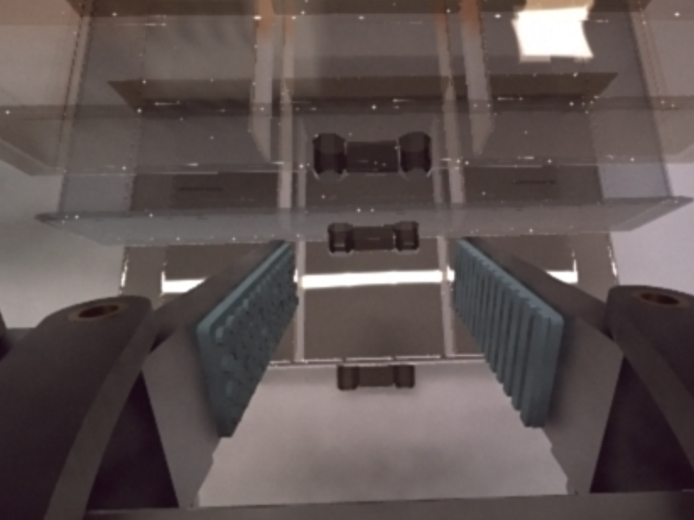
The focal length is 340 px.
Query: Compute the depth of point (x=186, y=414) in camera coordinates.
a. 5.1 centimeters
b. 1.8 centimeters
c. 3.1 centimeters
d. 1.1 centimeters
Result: a. 5.1 centimeters
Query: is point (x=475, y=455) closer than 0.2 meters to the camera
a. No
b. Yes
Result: b. Yes
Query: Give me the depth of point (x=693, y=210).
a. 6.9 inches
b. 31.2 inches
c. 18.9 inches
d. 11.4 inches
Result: a. 6.9 inches
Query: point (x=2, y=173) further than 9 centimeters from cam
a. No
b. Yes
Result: b. Yes
